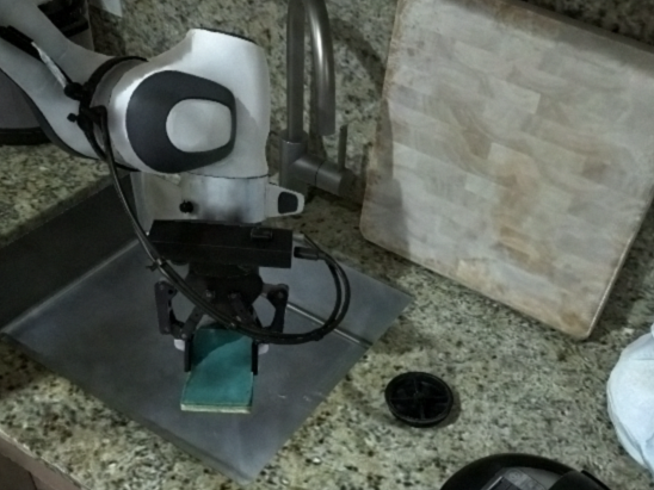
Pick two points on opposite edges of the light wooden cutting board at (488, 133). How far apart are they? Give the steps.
Real size ≈ 37.1 cm
Endpoints: (383, 86), (649, 206)
Apparent size = √((649 - 383)² + (206 - 86)²) = 292 px
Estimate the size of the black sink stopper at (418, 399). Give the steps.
Real size ≈ 8.1 cm
Endpoints: (385, 399), (453, 399)
Apparent size = 453 - 385 = 68 px
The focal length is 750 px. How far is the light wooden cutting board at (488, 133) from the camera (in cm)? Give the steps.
Depth = focal length · real size / apparent size = 750 · 37.1 / 292 = 95.3 cm
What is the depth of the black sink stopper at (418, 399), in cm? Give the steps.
Depth = focal length · real size / apparent size = 750 · 8.1 / 68 = 89.3 cm
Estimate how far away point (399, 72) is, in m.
0.958
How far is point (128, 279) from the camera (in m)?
1.234
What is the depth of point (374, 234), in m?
1.108
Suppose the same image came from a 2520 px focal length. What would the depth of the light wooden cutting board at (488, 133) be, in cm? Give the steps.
Depth = focal length · real size / apparent size = 2520 · 37.1 / 292 = 320.2 cm
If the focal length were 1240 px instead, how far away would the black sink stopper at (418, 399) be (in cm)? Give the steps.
Depth = focal length · real size / apparent size = 1240 · 8.1 / 68 = 147.7 cm
